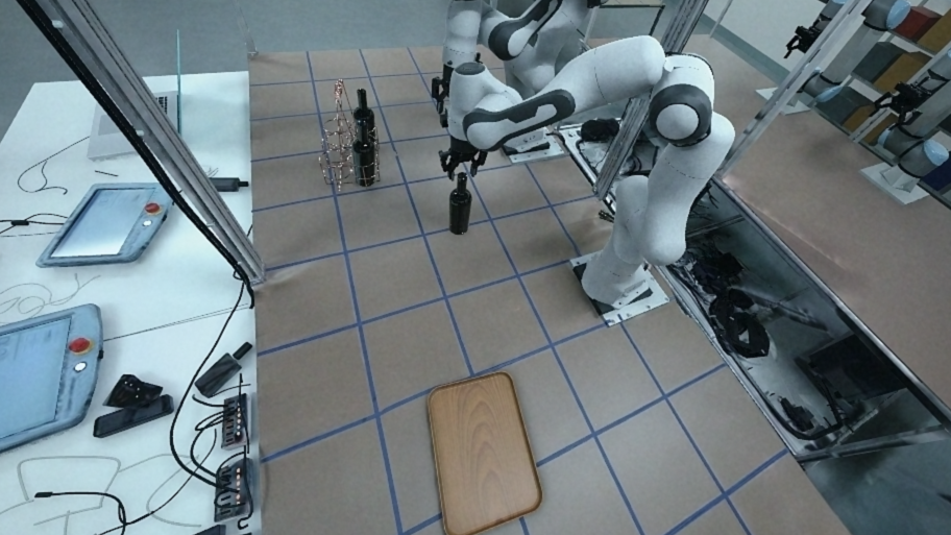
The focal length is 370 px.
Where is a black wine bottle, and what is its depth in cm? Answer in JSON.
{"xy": [460, 196], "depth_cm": 111.9}
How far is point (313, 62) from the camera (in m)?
1.736
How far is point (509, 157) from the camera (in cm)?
153.1
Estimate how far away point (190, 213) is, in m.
0.767
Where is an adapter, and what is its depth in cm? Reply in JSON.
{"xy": [221, 370], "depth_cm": 92.4}
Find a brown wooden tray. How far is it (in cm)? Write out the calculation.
Pixel: (472, 483)
Opposite edges: (435, 467), (529, 443)
Size in the image = √((529 - 435)² + (467 - 443)²) = 97 px
Physical size ≈ 22.0 cm
Depth = focal length × physical size / size in the image = 370 × 22.0 / 97 = 83.9 cm
